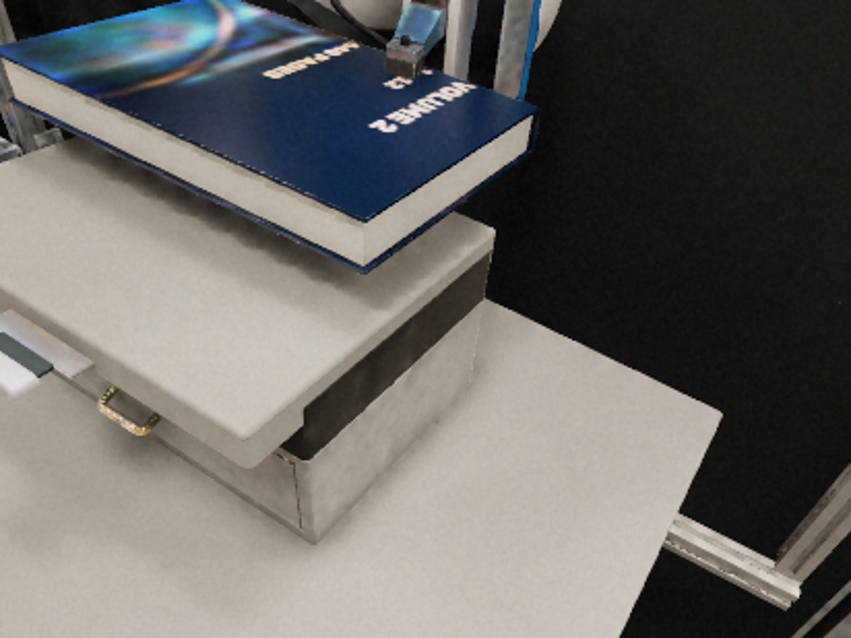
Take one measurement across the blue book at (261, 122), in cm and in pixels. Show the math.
Actual size ≈ 24.3 cm
Edge pixels: (28, 39), (471, 198)
Size in the image = √((471 - 28)² + (198 - 39)²) = 471 px
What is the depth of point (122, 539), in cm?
35.0
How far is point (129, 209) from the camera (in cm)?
34.8
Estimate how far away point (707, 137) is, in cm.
61.5
